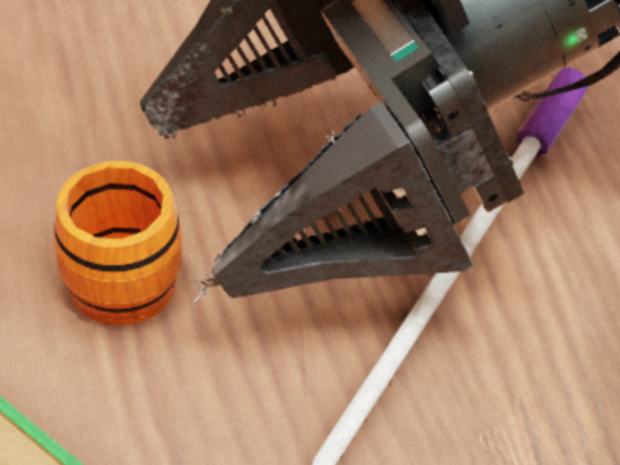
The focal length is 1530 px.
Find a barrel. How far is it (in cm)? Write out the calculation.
Pixel: (136, 221)
Edges: (118, 160), (118, 324)
Size in the image = 324 - 160 = 164 px
Real size ≈ 5.7 cm
Depth = focal length * real size / size in the image = 1530 * 5.7 / 164 = 53.2 cm
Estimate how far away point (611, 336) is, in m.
0.537
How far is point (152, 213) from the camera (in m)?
0.537
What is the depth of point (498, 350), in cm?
53.3
